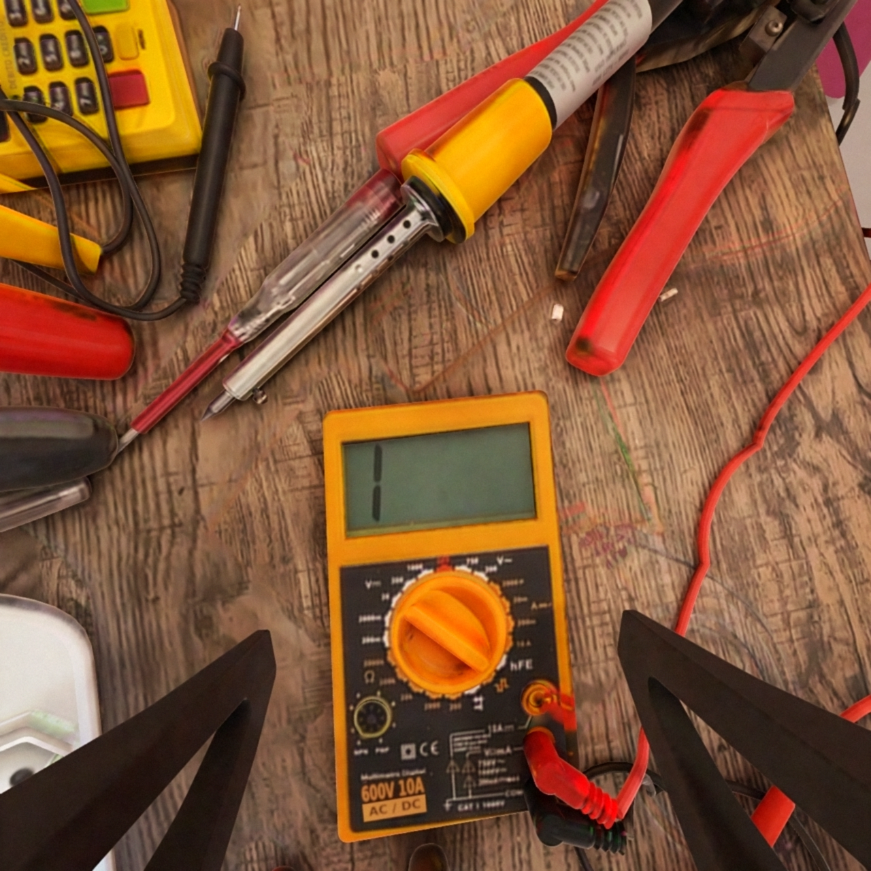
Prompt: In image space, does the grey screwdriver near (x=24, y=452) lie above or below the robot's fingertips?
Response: Above

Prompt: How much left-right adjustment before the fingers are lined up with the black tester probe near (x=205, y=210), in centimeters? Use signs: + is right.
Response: -8.4

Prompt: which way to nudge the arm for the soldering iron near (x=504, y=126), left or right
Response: right

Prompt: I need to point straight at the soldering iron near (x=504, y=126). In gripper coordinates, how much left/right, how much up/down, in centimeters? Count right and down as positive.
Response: 1.9, -13.2

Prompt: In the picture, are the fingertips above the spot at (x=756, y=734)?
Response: Yes

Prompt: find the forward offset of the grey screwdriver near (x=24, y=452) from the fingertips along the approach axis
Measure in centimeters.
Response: 2.7

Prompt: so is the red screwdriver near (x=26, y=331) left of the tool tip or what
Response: Yes

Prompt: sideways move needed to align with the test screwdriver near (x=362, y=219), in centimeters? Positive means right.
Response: -2.7

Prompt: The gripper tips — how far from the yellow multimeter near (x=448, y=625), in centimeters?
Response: 1.7

